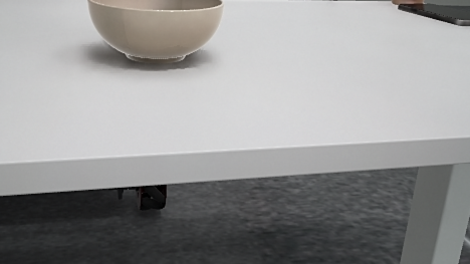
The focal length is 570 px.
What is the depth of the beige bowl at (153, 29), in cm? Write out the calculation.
Physical span ≈ 13.3 cm
Opposite edges: (94, 26), (218, 26)
Apparent span = 218 - 94 = 124 px
Distance = focal length * physical span / apparent span = 570 * 13.3 / 124 = 61.1 cm
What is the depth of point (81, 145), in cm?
40.4
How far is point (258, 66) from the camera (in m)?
0.632
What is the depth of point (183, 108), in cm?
48.7
